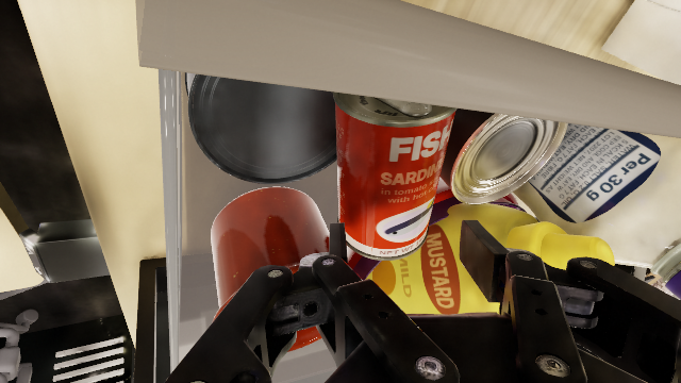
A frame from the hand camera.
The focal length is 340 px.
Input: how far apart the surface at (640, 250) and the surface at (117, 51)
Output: around 259 millimetres
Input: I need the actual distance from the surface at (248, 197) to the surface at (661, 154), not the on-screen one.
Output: around 220 millimetres
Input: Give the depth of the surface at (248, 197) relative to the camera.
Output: around 222 millimetres
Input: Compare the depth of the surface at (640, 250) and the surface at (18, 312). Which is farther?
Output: the surface at (18, 312)
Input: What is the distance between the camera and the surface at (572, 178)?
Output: around 181 millimetres
